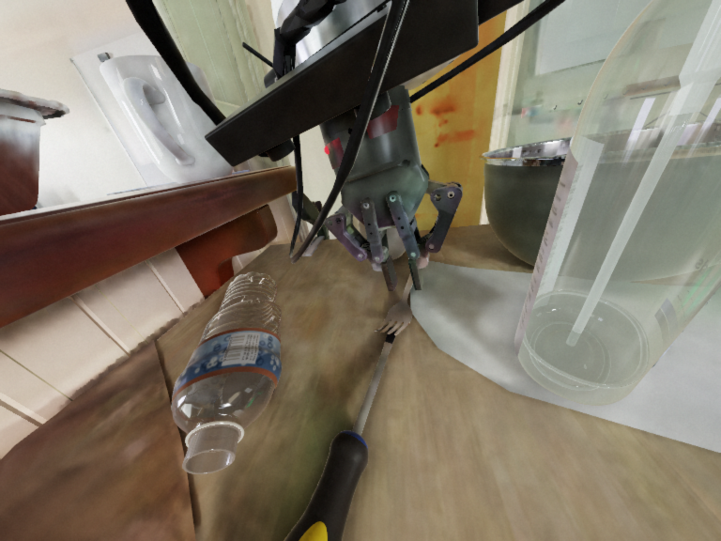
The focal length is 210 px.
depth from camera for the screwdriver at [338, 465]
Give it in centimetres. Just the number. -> 11.0
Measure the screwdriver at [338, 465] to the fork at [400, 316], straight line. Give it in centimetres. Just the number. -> 13.7
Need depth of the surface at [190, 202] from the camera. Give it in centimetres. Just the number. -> 17.8
